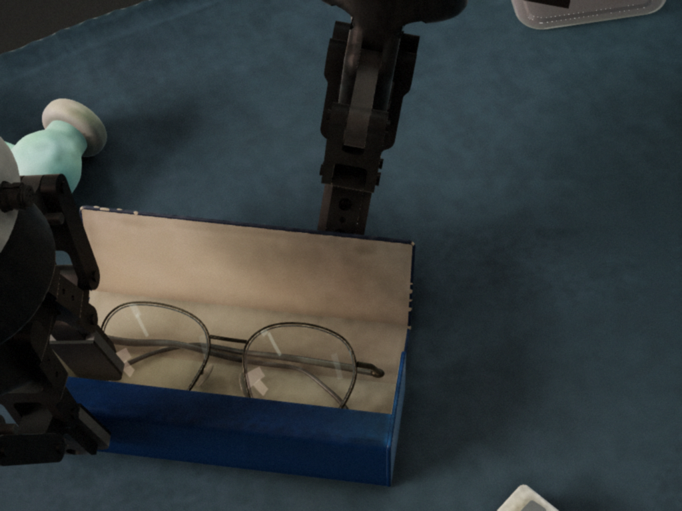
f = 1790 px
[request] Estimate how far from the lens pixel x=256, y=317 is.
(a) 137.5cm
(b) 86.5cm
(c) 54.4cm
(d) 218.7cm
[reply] (b)
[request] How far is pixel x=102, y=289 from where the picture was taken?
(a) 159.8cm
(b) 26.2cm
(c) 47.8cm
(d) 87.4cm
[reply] (d)
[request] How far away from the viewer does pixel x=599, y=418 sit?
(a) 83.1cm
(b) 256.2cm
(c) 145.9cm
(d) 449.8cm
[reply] (a)
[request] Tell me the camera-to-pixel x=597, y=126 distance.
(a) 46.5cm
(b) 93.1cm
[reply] (b)
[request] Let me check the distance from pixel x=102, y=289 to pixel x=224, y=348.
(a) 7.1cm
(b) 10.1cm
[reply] (a)
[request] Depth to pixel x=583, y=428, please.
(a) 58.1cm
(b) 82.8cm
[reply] (b)
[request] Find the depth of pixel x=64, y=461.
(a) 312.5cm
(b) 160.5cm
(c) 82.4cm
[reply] (c)
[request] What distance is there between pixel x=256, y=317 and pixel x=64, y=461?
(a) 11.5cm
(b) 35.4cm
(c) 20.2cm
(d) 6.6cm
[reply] (a)
